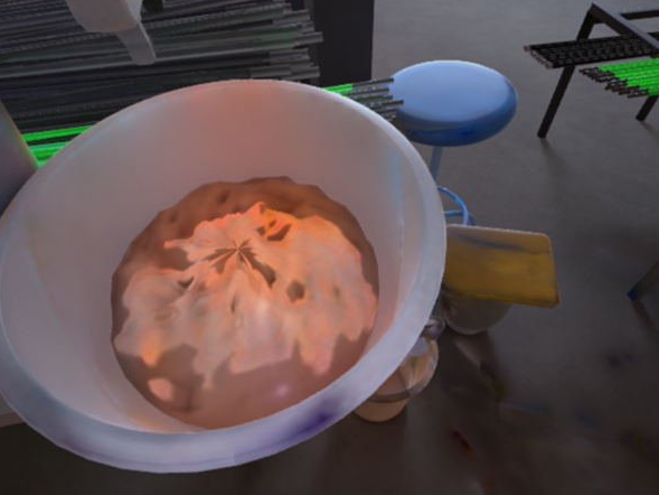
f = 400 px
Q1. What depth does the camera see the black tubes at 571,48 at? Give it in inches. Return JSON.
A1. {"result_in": 46.5}

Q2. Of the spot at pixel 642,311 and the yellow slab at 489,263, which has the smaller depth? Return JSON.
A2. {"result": "yellow slab at 489,263"}

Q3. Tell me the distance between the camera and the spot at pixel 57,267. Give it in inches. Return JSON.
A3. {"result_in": 9.7}

